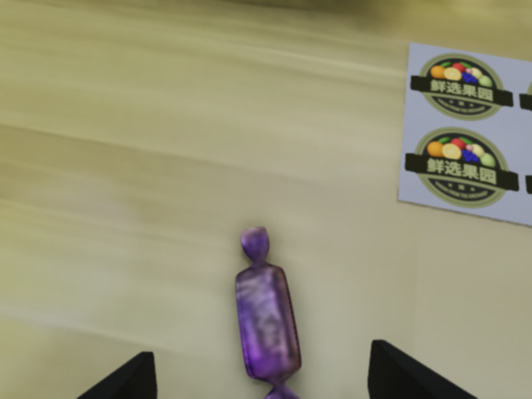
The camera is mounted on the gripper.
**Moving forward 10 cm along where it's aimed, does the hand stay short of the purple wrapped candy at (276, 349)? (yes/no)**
no

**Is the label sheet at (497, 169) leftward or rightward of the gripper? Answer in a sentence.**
In this image, the label sheet at (497, 169) sits on the gripper's right.

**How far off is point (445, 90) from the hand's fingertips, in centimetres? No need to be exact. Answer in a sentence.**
From the fingertips, the distance to point (445, 90) comes to 19 cm.

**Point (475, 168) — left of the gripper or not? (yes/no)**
no

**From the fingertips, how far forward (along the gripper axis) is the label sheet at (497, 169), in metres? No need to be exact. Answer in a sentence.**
The fingertips would draw level with the label sheet at (497, 169) after a forward move of 0.12 m.

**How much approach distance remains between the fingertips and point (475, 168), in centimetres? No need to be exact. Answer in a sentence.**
The forward offset of point (475, 168) from the gripper's fingertips along the tool axis is 12 cm.

